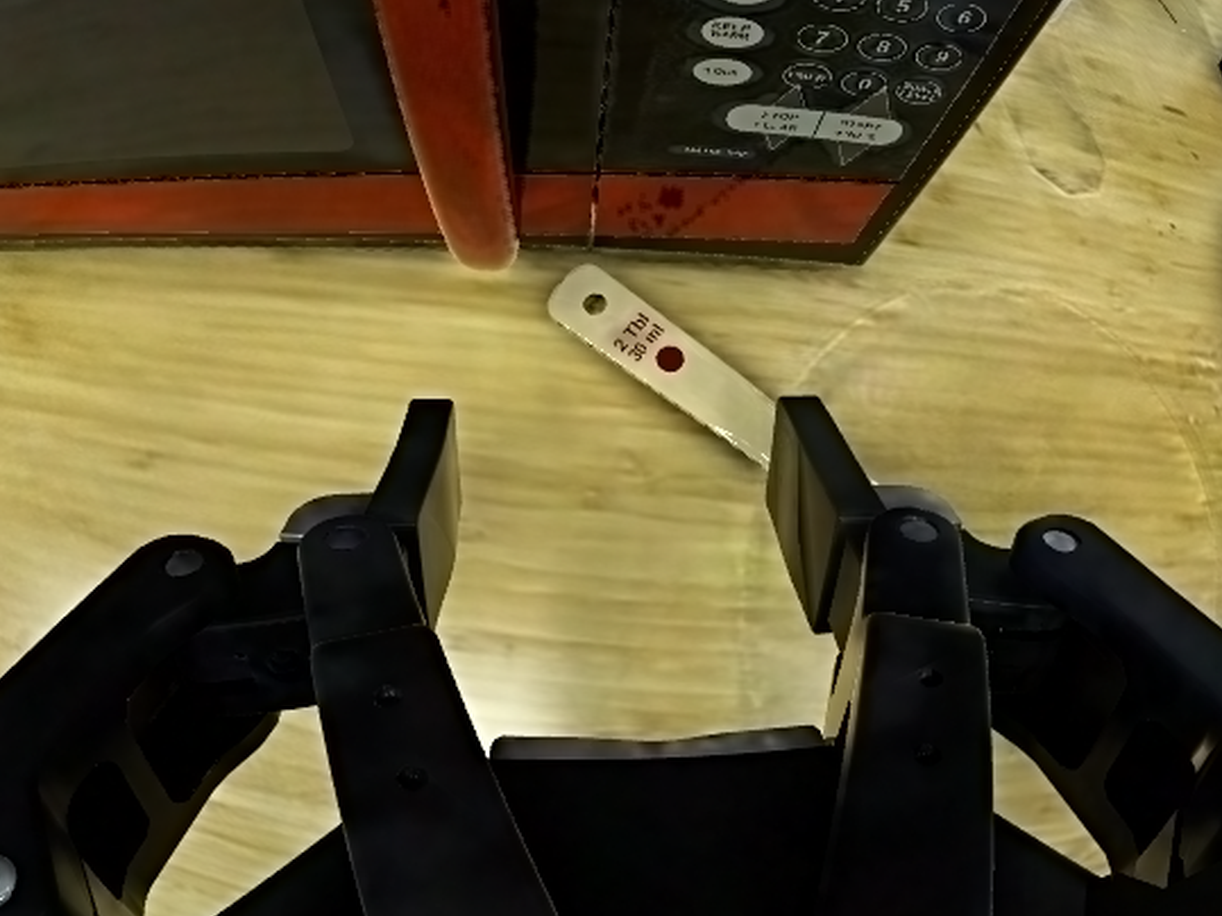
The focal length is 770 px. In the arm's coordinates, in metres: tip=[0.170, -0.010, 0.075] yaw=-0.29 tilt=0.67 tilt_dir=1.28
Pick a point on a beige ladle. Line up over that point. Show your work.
Beige ladle: at (726, 404)
Spot straight below the gripper: (587, 515)
Offset right in the image ~ 0.049 m
Offset up in the image ~ 0.038 m
Image right, in the arm's axes = (cos(yaw), sin(yaw)) = (cos(-0.29), sin(-0.29)) = (0.958, -0.286)
Image up, in the arm's axes = (-sin(yaw), cos(yaw)) = (0.286, 0.958)
Move = offset right * image right + offset up * image up = 0.049 * (0.958, -0.286) + 0.038 * (0.286, 0.958) = (0.058, 0.022) m
Target = tip + move = (0.170, -0.010) + (0.058, 0.022) = (0.228, 0.012) m
Length of the move = sqrt(0.058**2 + 0.022**2) = 0.062 m
Lined up already (within 0.02 m)? 0.062 >= 0.02, so no
